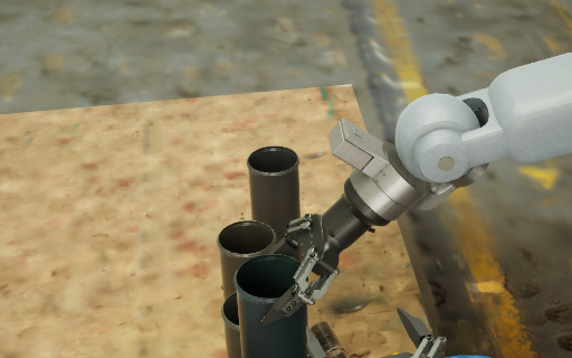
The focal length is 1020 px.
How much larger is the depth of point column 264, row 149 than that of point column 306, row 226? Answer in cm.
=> 52.7
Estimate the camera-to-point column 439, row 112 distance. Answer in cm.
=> 108.7
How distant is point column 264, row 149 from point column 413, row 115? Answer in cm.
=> 65.9
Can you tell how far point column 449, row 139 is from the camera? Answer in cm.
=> 107.6
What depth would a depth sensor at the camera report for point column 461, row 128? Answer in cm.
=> 108.4
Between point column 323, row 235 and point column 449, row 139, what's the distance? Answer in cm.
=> 19.3
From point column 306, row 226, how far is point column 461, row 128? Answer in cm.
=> 23.2
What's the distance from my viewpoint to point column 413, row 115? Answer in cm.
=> 109.9
